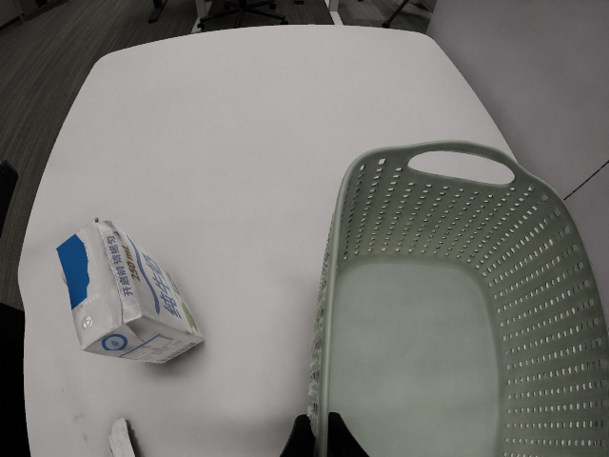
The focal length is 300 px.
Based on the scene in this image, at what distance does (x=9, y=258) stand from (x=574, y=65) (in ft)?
6.098

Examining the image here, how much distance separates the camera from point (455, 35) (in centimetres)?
38.2

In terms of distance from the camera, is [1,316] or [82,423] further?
[1,316]

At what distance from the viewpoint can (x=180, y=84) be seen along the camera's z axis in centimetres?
34.0

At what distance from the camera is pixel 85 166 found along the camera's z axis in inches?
10.93

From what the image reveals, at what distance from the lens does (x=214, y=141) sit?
297 millimetres

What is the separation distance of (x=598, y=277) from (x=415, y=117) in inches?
11.02

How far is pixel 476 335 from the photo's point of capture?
0.591 feet

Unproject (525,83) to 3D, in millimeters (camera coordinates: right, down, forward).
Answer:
(271, -178, 272)

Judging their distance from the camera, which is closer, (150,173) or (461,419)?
(461,419)

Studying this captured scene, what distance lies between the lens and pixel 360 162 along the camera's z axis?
0.126 meters

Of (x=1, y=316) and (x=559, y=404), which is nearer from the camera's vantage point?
(x=559, y=404)

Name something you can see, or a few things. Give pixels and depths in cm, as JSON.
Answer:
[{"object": "green basket", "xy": [400, 309], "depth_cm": 18.7}, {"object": "white waste paper", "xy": [126, 448], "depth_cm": 15.2}]

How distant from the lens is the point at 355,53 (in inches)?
15.29

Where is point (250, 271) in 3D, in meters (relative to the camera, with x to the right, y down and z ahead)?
(-0.043, 0.035, 0.238)

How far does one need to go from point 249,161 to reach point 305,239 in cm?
9.8

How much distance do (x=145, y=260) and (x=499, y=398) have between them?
0.251 meters

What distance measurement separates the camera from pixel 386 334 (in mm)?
178
